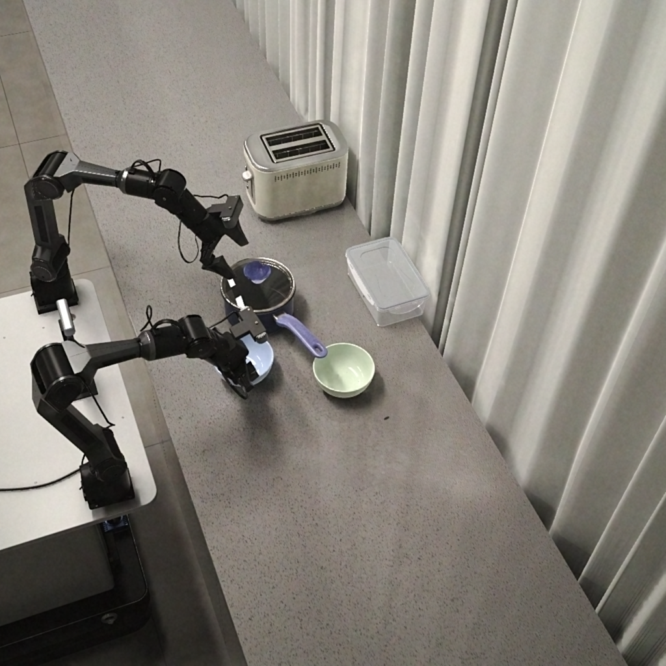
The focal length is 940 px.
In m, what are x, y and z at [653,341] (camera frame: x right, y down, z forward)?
(0.475, 0.013, 1.396)

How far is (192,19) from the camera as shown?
2.946 meters

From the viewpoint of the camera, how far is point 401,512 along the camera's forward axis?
73.01 inches

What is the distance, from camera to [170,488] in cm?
282.9

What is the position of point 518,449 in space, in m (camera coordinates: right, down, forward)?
(0.380, 0.240, 1.932)

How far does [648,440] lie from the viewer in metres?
1.552

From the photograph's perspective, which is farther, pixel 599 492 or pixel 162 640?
pixel 162 640

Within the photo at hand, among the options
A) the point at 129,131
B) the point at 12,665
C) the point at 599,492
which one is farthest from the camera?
the point at 129,131

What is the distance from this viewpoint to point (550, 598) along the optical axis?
1748 mm

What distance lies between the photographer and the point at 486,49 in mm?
1631

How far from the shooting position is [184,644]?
8.280 feet

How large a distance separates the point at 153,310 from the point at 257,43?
1169 millimetres

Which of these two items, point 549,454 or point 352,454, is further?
point 352,454

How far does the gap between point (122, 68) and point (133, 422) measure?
1.200 m

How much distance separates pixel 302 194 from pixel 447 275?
464mm

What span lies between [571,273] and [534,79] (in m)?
0.321

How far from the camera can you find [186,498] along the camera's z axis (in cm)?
231.8
